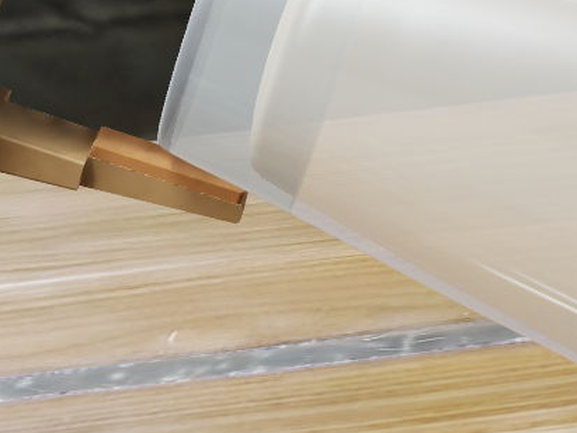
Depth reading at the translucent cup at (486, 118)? ~323 millimeters.
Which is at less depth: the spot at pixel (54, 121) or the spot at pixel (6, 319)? The spot at pixel (54, 121).
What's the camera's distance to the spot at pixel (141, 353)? ~690 millimeters.
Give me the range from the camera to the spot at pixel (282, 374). ~658 millimeters.
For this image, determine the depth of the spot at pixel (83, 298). ~746 millimeters.
